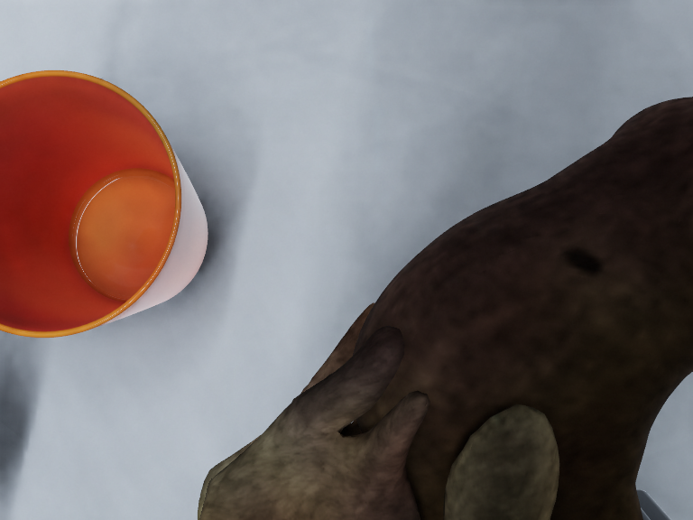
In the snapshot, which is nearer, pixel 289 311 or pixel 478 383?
pixel 478 383

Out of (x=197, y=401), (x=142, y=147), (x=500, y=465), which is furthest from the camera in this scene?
(x=197, y=401)

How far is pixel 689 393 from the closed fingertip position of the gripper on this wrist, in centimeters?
16.2

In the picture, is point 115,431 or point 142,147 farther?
point 115,431

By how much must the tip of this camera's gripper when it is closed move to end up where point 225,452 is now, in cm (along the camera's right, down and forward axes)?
(-7.8, 1.7, 14.0)

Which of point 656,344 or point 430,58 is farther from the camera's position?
point 430,58

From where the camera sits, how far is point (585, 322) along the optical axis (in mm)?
107

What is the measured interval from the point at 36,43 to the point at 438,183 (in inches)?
6.66

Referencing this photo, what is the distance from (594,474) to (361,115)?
217mm

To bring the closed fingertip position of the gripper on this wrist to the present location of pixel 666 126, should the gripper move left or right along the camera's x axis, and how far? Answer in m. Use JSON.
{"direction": "right", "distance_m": 0.019}

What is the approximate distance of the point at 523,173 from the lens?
0.308m

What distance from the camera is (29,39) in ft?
1.062

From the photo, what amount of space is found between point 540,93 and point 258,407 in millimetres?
161

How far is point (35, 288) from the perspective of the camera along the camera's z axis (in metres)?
0.272

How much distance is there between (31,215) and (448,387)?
217mm

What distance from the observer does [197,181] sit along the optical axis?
0.314 metres

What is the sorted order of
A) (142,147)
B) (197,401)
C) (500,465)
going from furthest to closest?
(197,401) → (142,147) → (500,465)

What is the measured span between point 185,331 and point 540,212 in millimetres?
210

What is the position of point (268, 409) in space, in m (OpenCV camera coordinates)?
(-0.029, 0.056, 0.305)

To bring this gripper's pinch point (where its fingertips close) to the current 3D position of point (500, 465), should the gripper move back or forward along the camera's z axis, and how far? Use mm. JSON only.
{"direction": "back", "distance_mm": 63}

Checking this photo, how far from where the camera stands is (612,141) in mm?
137

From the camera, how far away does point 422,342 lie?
0.378ft

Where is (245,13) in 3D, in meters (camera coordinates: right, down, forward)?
(-0.040, -0.097, 0.319)

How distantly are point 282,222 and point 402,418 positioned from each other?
0.206m

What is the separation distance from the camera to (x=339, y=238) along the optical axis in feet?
1.015

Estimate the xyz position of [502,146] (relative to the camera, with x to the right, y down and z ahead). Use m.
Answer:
(0.059, -0.043, 0.309)

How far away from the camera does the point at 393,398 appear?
11.6 centimetres
